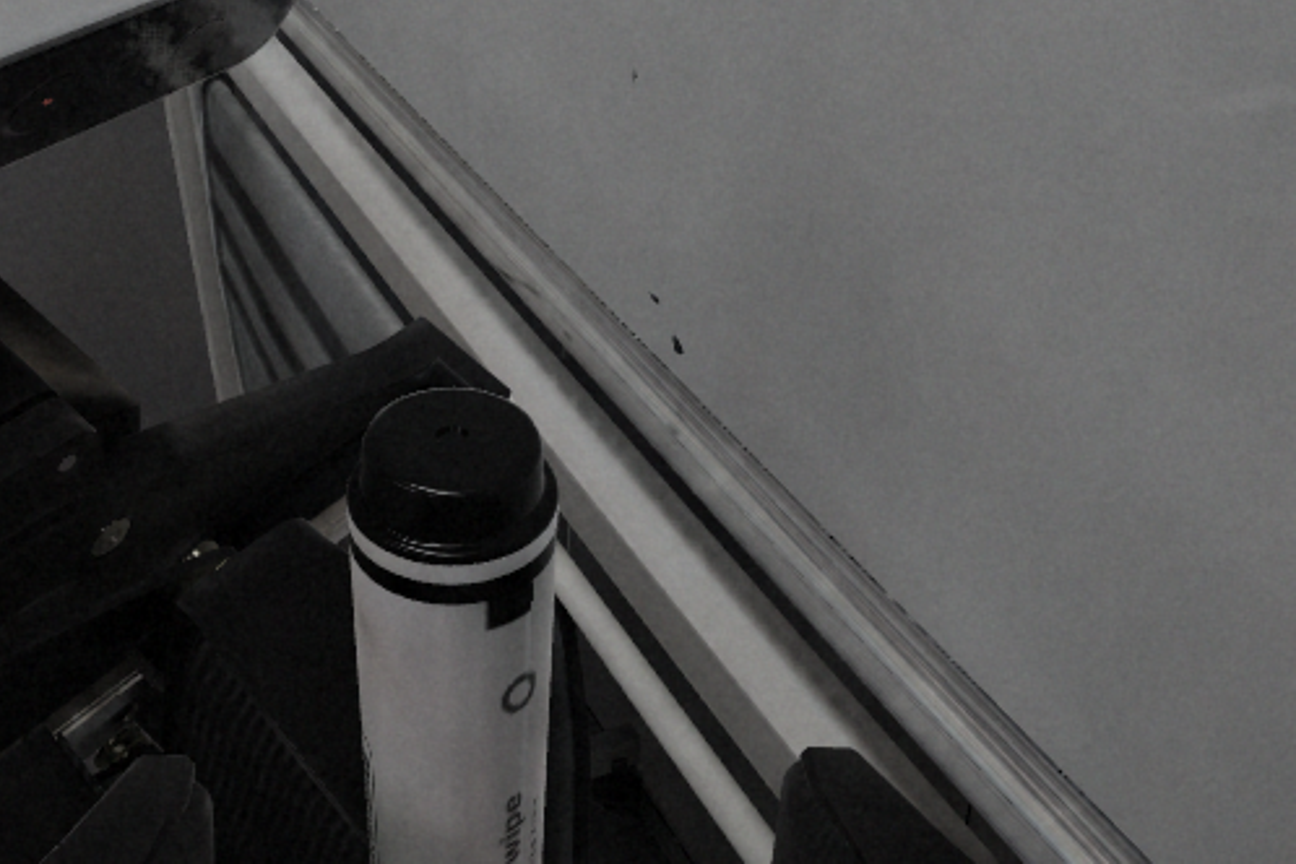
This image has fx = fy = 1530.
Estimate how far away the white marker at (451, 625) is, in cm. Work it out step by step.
True size ≈ 1.5 cm
Opposite edges: (353, 625), (551, 625)
Size in pixels = 551 - 353 = 198 px
Distance from the camera = focal length * true size / size in pixels = 1530 * 1.5 / 198 = 11.6 cm
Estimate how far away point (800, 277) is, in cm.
26.8
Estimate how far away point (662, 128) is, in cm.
30.3
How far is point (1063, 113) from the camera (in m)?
0.195
